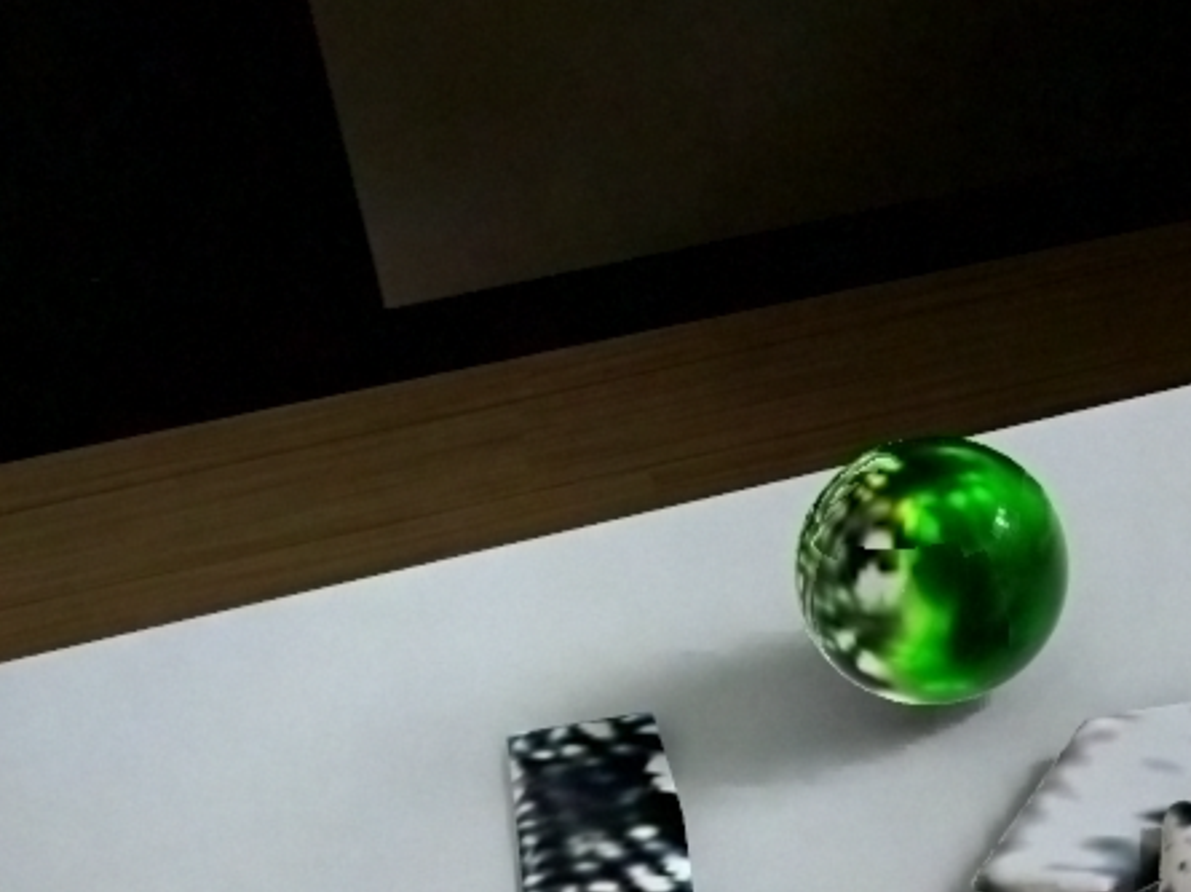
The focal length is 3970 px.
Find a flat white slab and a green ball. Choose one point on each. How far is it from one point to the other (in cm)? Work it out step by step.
Flat white slab: pixel (1106, 767), depth ~ 89.0 cm
Green ball: pixel (892, 598), depth ~ 91.2 cm
Offset in the image plane ~ 5.9 cm
Depth offset = 91.2 - 89.0 = 2.2 cm
Straight-line distance = sqrt(offset in the image plane**2 + depth offset**2) = sqrt(5.9**2 + 2.2**2) = 6.3 cm
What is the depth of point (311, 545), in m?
2.654
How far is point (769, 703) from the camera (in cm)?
96.1
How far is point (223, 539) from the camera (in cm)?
268.7
